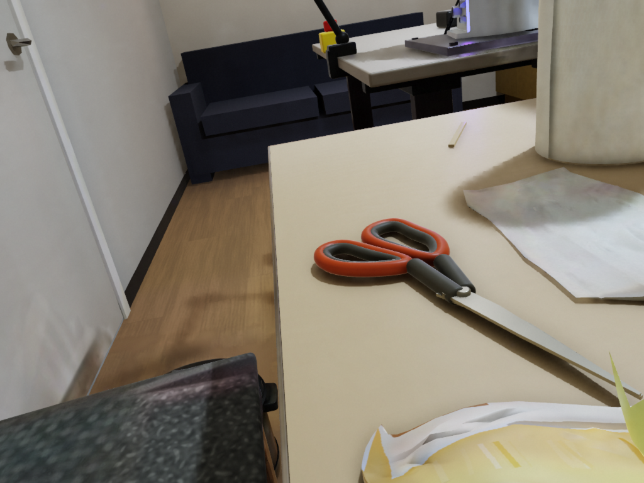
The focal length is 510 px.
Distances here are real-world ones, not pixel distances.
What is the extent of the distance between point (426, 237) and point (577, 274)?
0.297 feet

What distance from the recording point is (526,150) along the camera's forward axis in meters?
0.484

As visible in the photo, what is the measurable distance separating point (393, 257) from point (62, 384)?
52.81 inches

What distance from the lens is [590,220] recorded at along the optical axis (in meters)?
0.323

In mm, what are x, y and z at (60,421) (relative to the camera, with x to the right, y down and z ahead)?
(-349, 241, 686)

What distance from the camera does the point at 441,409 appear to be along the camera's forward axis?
20.0 centimetres

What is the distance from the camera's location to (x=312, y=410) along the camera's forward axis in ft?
0.692

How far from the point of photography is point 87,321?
1.583 m

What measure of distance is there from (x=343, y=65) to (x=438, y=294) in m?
1.058

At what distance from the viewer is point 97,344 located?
63.91 inches

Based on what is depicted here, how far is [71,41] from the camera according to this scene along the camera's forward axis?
1883 mm

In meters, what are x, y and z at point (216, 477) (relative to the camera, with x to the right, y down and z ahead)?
(-0.116, 0.259, 0.562)

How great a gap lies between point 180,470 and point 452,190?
1.418 ft

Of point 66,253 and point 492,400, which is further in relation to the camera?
point 66,253

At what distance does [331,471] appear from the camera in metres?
0.181

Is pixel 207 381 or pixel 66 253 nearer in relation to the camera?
pixel 207 381

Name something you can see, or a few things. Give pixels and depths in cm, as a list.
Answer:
- white napkin [560,216]: 33.5 cm
- yellow snack bag [634,425]: 12.5 cm
- scissors [448,289]: 26.1 cm

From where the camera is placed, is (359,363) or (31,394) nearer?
(359,363)
